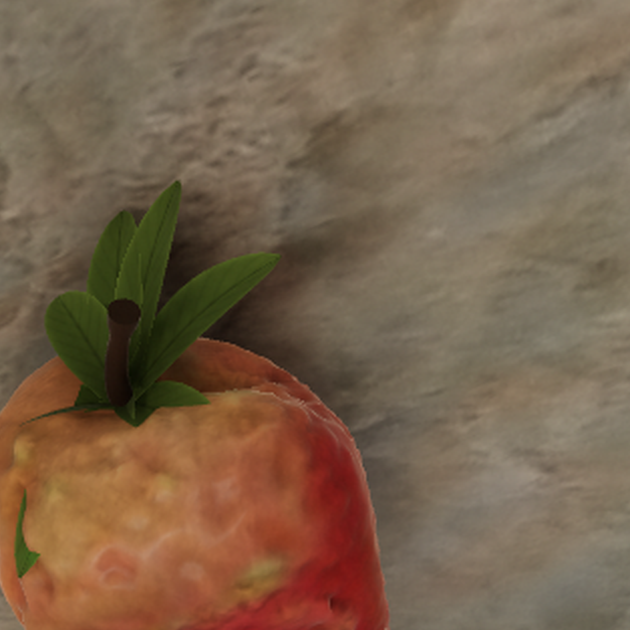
What's the depth to point column 520, row 87?
[1] 1.814 m
[2] 0.408 m
[3] 0.860 m
[4] 0.193 m
Answer:
4
How far does the camera sit from point column 578, row 119?
[1] 0.425 m
[2] 0.917 m
[3] 0.196 m
[4] 0.091 m
Answer:
3
I want to know how far point column 417, row 204 is from the camera.
[1] 0.826 m
[2] 0.199 m
[3] 0.405 m
[4] 1.684 m
Answer:
2
